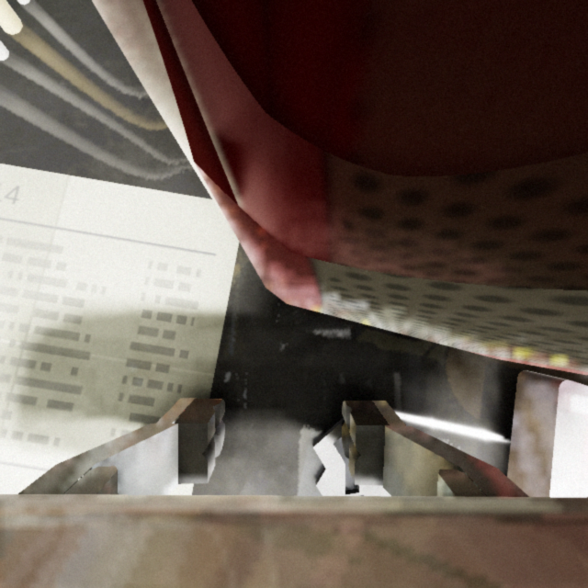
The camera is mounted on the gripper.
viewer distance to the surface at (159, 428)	62 millimetres.
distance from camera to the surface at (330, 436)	83 millimetres.
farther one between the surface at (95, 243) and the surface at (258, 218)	The surface at (95, 243).
